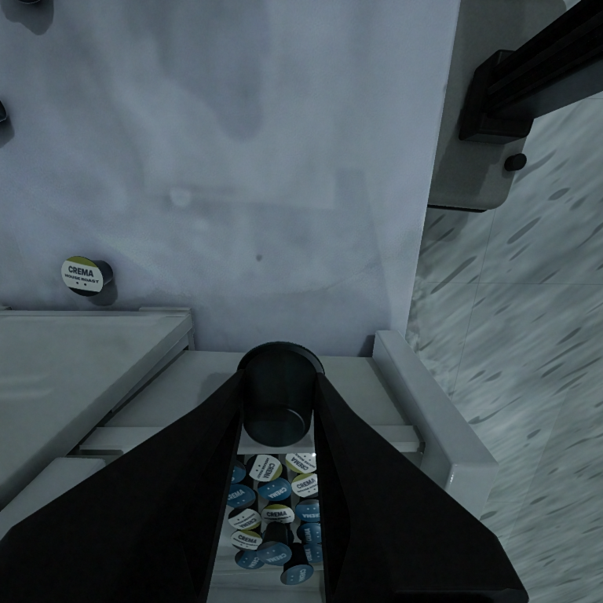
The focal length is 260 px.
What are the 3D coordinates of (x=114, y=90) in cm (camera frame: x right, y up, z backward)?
(-15.7, 17.7, -22.3)

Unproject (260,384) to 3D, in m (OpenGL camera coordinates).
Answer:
(-0.015, -0.030, -0.097)

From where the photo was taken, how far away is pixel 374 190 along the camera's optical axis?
24.3 centimetres

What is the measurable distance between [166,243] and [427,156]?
0.257m

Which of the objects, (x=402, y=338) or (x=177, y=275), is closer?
(x=402, y=338)

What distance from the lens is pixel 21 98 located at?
0.741 feet

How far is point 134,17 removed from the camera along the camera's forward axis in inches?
8.14

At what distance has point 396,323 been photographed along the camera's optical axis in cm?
28.5

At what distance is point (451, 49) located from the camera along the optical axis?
0.208m

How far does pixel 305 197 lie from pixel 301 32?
4.73 inches

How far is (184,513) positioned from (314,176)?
24.4 centimetres

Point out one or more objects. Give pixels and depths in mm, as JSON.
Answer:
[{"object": "white capsule", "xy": [268, 513], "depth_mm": 304}, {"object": "blue capsule", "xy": [272, 488], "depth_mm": 296}]

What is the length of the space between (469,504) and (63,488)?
18.7 centimetres

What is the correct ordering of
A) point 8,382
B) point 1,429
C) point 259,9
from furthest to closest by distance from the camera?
1. point 259,9
2. point 8,382
3. point 1,429

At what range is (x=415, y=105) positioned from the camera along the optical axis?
0.221 metres

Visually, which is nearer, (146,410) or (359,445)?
(359,445)

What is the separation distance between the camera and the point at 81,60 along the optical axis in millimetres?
216

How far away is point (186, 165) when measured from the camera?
0.240 meters
